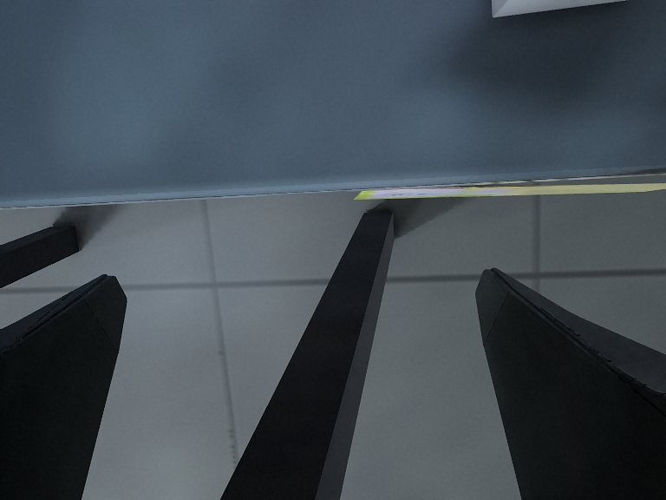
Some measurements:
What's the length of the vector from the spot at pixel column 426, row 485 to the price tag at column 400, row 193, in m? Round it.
1.09
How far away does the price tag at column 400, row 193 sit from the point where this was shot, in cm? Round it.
28
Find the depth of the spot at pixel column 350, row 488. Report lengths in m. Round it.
1.26
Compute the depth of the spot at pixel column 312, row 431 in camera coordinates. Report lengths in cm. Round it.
40
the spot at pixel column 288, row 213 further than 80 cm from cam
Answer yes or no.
yes
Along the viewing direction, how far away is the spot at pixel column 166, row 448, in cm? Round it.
131
